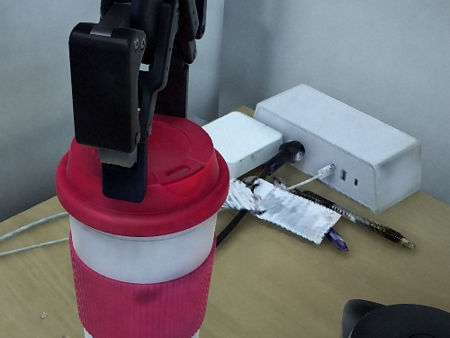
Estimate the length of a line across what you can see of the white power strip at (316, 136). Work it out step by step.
True size ~ 20.0 cm
Opposite edges: (256, 106), (420, 188)
Size in pixels = sqrt((420 - 256)**2 + (188 - 106)**2) = 183 px
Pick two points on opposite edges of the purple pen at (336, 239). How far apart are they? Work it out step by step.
True size ~ 2.9 cm
Opposite edges: (328, 231), (348, 251)
Size in pixels = sqrt((348 - 328)**2 + (251 - 231)**2) = 28 px
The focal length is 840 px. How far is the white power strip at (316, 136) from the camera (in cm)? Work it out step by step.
Distance = focal length * true size / size in pixels = 840 * 20.0 / 183 = 91.8 cm
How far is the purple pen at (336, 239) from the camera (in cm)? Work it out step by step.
Distance = focal length * true size / size in pixels = 840 * 2.9 / 28 = 87.0 cm
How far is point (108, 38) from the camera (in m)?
0.345
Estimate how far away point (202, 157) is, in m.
0.444
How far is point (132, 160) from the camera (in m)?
0.399
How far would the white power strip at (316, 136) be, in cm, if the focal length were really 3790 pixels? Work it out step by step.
Distance = focal length * true size / size in pixels = 3790 * 20.0 / 183 = 414.2 cm
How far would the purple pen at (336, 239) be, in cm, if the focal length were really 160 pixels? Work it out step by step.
Distance = focal length * true size / size in pixels = 160 * 2.9 / 28 = 16.6 cm
